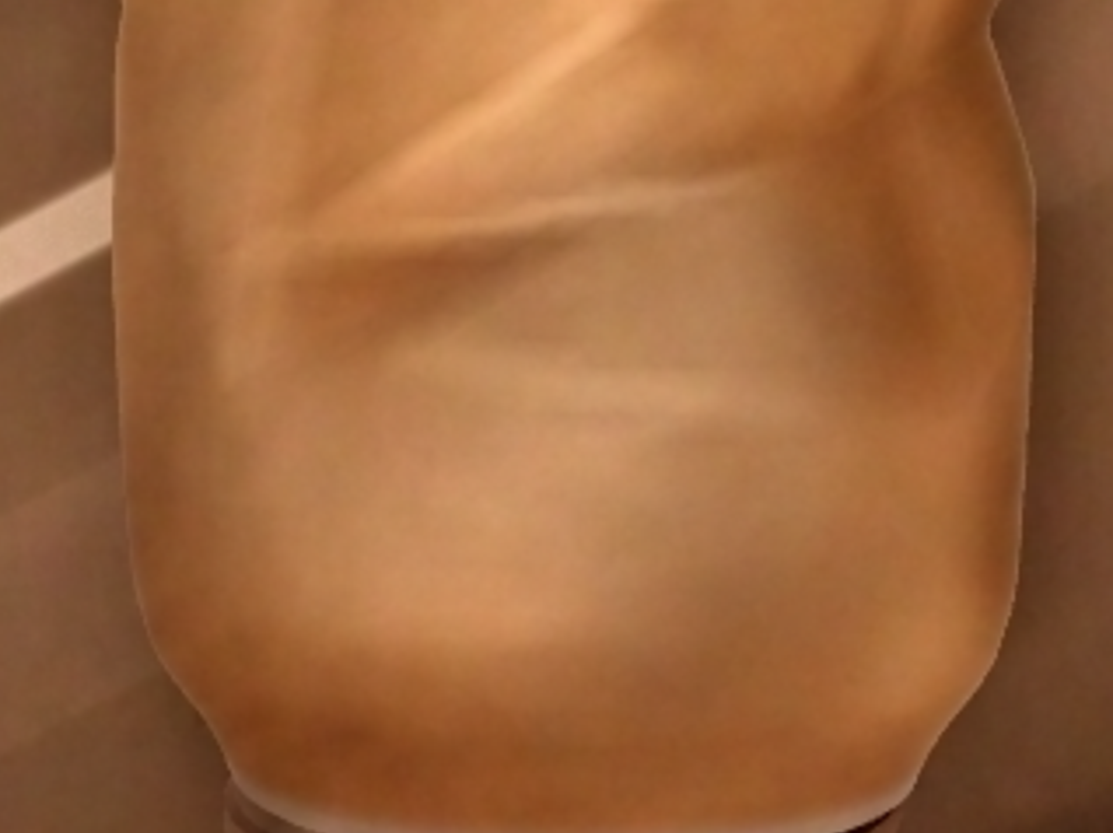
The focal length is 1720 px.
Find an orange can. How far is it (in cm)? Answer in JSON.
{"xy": [680, 526], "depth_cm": 10.6}
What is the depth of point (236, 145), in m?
0.112
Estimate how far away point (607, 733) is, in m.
0.108
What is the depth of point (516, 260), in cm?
10.7
